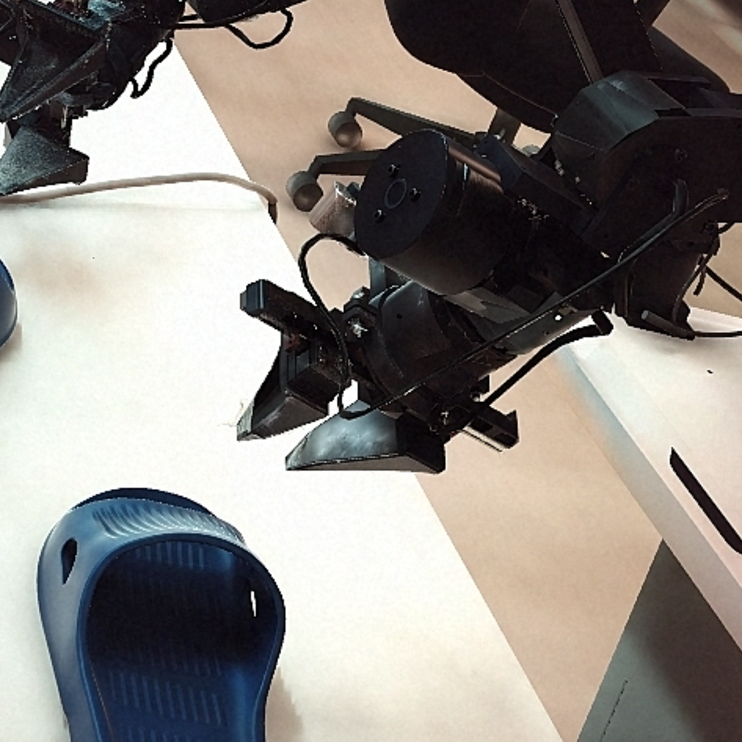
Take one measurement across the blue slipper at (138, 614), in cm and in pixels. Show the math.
Real size ≈ 12.4 cm
Edge pixels: (39, 614), (285, 614)
Size in the image = 285 − 39 = 246 px
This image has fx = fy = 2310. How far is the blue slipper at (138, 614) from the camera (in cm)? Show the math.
Distance = focal length × real size / size in the image = 2310 × 12.4 / 246 = 116.4 cm
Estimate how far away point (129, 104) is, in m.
1.87
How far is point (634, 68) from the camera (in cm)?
173.3
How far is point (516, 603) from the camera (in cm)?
299.2
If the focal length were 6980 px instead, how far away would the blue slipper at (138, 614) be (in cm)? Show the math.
Distance = focal length × real size / size in the image = 6980 × 12.4 / 246 = 351.8 cm
